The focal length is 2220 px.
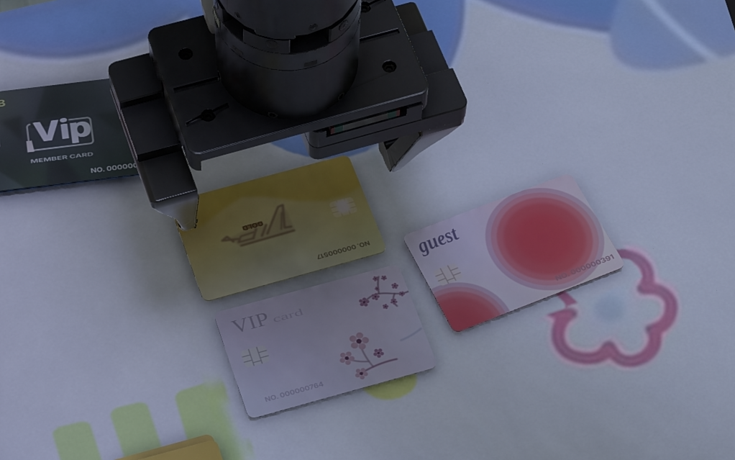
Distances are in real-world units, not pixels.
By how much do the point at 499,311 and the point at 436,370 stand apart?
4.0 centimetres

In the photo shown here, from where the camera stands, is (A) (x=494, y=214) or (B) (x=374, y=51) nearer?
(B) (x=374, y=51)

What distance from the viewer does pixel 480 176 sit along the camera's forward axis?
1.020m

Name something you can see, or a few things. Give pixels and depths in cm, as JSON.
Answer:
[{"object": "pale pink floral card", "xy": [313, 342], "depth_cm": 96.9}, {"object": "white card", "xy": [534, 265], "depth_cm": 99.4}]

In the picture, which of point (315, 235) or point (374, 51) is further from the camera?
point (315, 235)

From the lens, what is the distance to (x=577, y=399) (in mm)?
962

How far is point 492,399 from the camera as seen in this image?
3.150 feet

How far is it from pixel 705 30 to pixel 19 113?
329 mm

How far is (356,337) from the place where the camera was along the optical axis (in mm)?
971

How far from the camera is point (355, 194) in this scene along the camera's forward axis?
3.311 ft

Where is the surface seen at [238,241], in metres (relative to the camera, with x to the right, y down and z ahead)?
(-0.058, 0.005, 0.994)

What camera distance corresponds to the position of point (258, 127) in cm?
87.5

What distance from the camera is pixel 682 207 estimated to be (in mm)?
1016

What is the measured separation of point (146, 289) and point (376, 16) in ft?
0.559

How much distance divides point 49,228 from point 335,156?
135 mm

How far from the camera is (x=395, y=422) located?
37.51 inches

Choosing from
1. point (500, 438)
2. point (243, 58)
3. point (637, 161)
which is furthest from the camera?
point (637, 161)

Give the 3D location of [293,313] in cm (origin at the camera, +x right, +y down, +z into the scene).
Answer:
(-3.2, 3.7, 97.6)
